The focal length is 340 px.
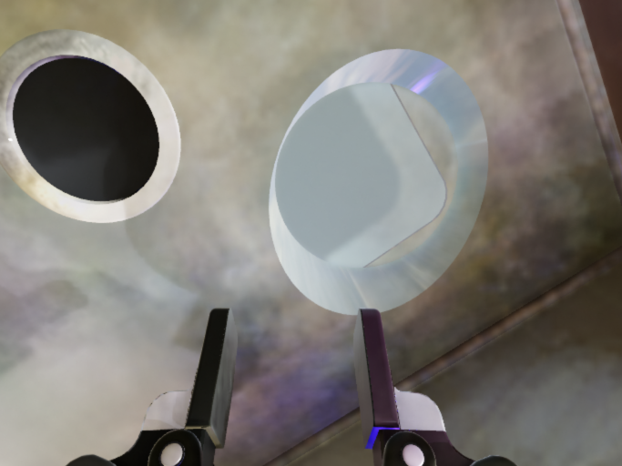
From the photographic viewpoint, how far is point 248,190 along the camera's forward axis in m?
0.213

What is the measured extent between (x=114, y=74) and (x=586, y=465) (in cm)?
33.2

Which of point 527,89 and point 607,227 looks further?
point 607,227

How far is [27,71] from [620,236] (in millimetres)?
394

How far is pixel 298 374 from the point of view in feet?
0.862

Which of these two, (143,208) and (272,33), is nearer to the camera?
(272,33)

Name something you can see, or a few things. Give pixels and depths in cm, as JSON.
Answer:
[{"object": "translucent bowl", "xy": [351, 206], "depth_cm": 22.3}]

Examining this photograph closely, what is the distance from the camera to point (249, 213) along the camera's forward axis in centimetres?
21.8

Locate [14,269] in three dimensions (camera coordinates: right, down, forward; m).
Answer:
(-0.191, 0.024, 0.211)

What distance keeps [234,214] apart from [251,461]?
22.1 cm

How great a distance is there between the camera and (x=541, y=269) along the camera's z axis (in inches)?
10.08

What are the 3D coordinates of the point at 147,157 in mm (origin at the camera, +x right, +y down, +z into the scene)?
(-104, -47, 214)

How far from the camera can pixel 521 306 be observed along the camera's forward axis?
0.868 ft

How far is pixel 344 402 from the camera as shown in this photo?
277 mm

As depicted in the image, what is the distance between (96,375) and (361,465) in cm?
20.6

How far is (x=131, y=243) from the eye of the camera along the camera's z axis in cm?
21.5

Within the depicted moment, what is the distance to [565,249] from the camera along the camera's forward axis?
0.829 feet

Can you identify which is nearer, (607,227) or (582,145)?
(582,145)
